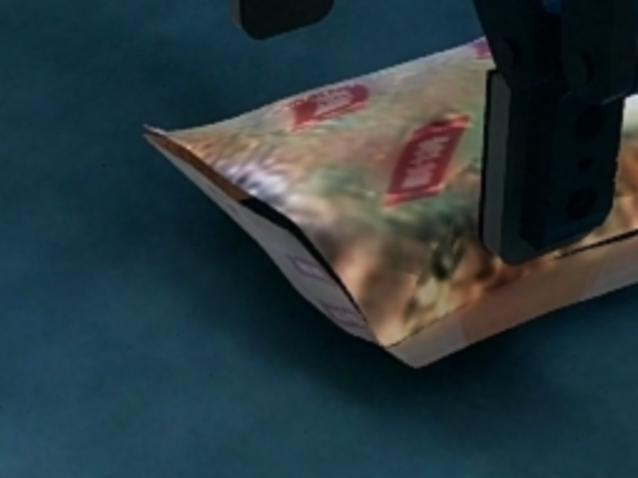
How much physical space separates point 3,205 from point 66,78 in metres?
0.053

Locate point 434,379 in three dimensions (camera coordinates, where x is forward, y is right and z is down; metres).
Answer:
(0.330, 0.022, 0.027)

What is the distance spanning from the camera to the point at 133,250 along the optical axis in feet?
1.194

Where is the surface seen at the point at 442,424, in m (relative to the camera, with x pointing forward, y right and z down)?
(0.320, 0.023, 0.034)

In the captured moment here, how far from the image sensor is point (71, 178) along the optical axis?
1.266ft

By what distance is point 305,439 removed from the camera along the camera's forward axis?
12.47 inches

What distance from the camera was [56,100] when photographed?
0.412 m

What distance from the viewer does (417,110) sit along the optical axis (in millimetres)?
341

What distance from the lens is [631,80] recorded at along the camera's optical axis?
0.260m

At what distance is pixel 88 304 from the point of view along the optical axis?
350 millimetres

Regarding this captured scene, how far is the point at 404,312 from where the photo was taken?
312mm

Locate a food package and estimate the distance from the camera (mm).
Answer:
(404, 200), 319 mm
